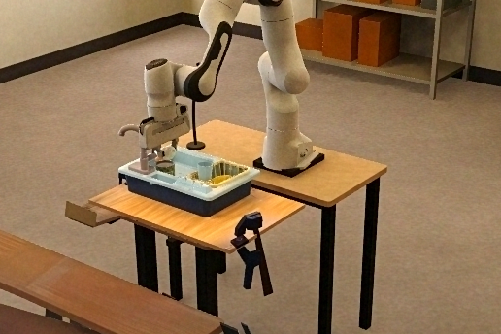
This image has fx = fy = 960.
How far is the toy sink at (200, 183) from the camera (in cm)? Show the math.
Physical size: about 39.6 cm
Edge pixels: (130, 162), (244, 197)
Apparent size = sqrt((244 - 130)^2 + (197 - 162)^2) = 119 px
Distance from the camera = focal length * physical size / apparent size = 960 * 39.6 / 119 = 319.5 cm
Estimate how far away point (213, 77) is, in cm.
291.7
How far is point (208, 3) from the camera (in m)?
2.972
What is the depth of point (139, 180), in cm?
314.4
